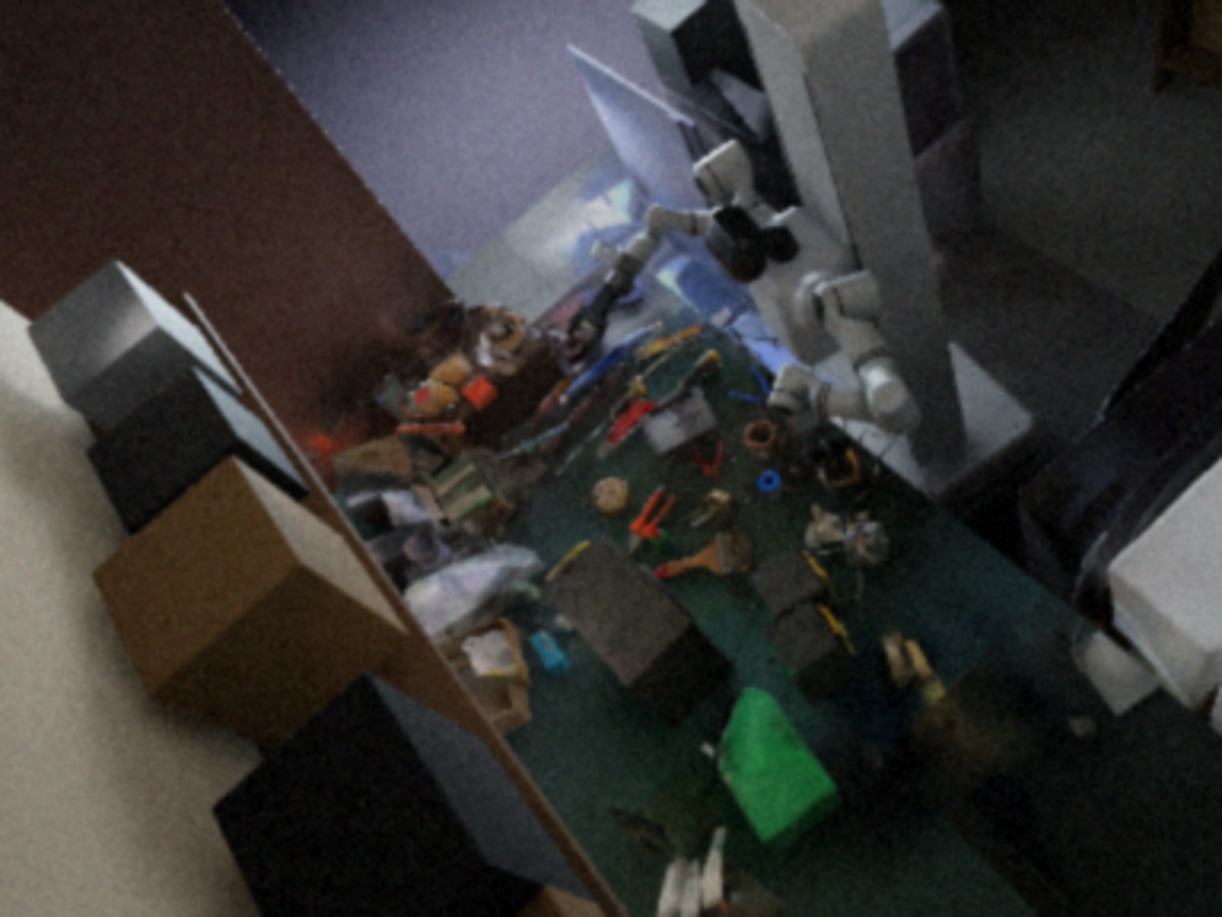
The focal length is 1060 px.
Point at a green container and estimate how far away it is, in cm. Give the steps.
Pixel: (762, 730)
Edges: (732, 718), (808, 827)
Apparent size = √((808 − 732)² + (827 − 718)²) = 133 px
Real size ≈ 23.7 cm
Distance from the camera = focal length × real size ÷ apparent size = 1060 × 23.7 ÷ 133 = 188.9 cm
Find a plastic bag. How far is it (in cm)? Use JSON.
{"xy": [488, 584], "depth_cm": 227.4}
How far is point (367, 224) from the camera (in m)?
2.325
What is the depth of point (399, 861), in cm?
96.7
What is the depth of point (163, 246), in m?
2.076
